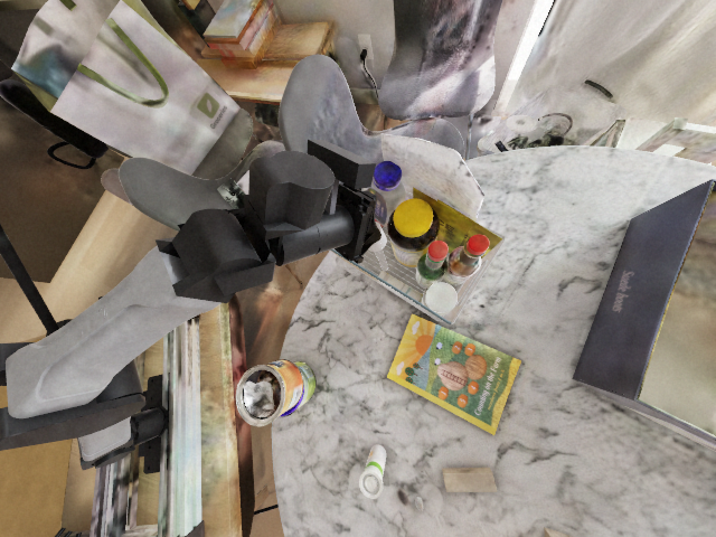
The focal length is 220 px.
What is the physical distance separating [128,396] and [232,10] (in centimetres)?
173.0

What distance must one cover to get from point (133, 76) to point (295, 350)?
1.126 metres

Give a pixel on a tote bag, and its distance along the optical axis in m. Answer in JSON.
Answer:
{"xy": [141, 110], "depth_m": 0.851}

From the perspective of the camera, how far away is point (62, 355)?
0.197 m

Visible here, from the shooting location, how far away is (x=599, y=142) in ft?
3.194

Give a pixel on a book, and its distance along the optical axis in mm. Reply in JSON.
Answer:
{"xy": [441, 361], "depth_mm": 406}

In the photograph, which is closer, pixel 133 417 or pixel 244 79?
pixel 133 417

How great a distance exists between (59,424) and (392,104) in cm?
116.7

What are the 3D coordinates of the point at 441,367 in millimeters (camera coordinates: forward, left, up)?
(405, -150, -179)

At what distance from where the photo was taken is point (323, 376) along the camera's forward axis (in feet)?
1.509

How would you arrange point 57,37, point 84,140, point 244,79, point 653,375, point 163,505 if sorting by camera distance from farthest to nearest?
point 244,79
point 84,140
point 57,37
point 163,505
point 653,375

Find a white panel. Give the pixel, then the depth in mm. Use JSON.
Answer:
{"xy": [451, 178], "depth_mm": 270}

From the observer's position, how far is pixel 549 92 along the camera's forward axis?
1.071 m

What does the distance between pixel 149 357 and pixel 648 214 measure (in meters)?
1.117

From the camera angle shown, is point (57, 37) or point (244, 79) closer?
point (57, 37)

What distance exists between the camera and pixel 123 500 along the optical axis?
0.501 m

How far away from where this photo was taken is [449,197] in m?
0.310

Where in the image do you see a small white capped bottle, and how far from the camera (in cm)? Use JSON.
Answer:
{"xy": [378, 454], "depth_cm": 37.5}

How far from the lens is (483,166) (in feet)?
1.589

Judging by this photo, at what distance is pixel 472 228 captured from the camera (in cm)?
32.4

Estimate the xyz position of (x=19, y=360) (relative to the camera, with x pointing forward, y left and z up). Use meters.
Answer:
(0.205, 0.309, -0.084)
